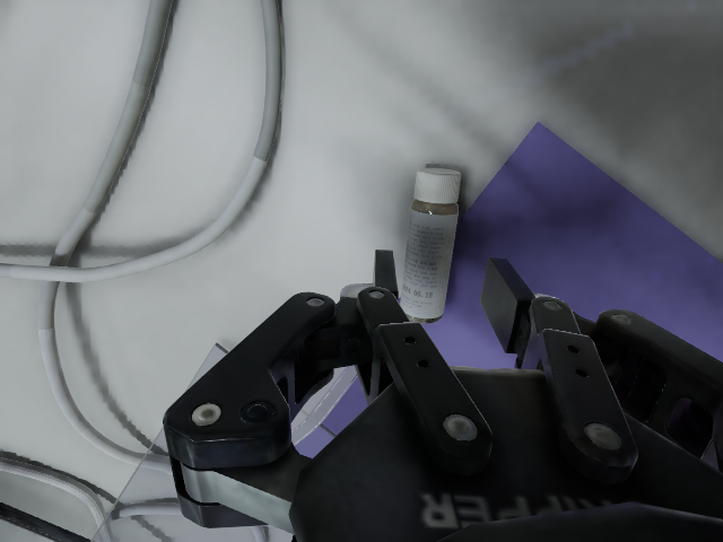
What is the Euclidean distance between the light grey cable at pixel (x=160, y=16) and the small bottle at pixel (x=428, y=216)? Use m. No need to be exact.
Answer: Approx. 0.14 meters
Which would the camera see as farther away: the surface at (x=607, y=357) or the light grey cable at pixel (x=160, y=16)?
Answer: The light grey cable at pixel (x=160, y=16)
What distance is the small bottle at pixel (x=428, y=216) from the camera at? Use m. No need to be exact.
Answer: Approx. 0.19 meters
